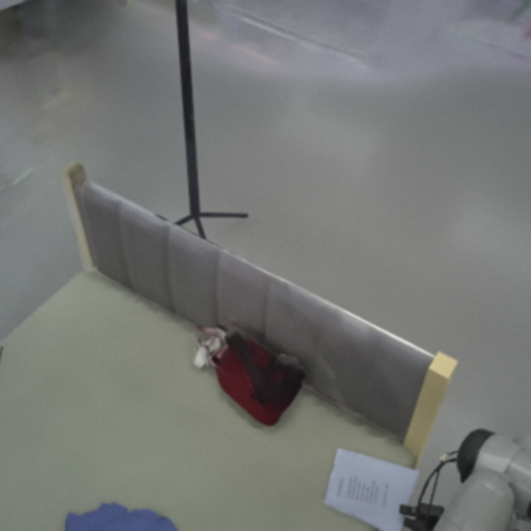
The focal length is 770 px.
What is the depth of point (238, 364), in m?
2.05
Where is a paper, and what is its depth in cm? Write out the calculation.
Position in the image: (381, 483)
Endpoints: (329, 479), (408, 503)
Apparent size = sqrt((408 - 329)**2 + (503 - 479)**2) = 83 px
Actual size ~ 20.7 cm
Depth = focal length * actual size / apparent size = 770 * 20.7 / 83 = 192.0 cm
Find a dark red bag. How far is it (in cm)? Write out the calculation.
Position in the image: (274, 376)
Endpoints: (236, 403), (269, 351)
Apparent size = sqrt((269 - 236)**2 + (403 - 351)**2) = 62 px
Actual size ~ 16.7 cm
Depth = focal length * actual size / apparent size = 770 * 16.7 / 62 = 207.4 cm
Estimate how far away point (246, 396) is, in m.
2.04
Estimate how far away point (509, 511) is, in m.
1.38
